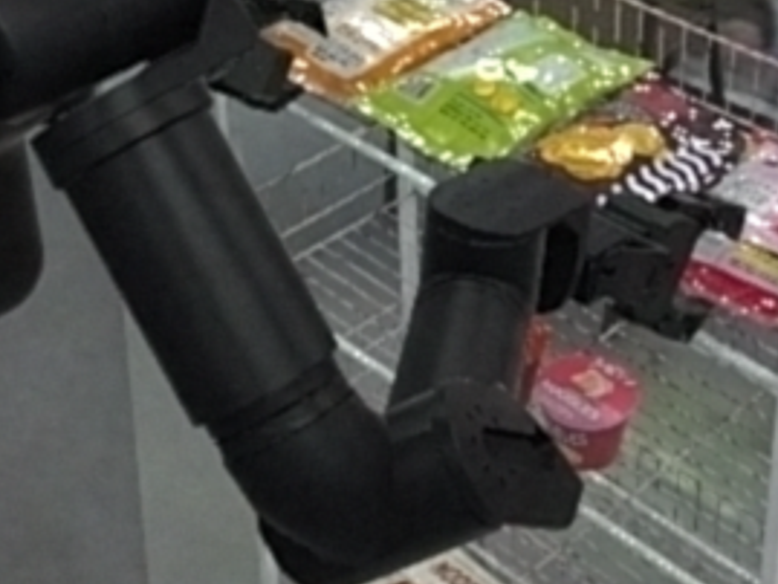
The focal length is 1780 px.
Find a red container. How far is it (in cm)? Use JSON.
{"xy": [585, 391], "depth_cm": 163.5}
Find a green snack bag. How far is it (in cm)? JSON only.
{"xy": [484, 108], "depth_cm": 160.1}
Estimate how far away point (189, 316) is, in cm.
85.5
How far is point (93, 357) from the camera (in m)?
2.735
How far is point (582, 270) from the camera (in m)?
1.176
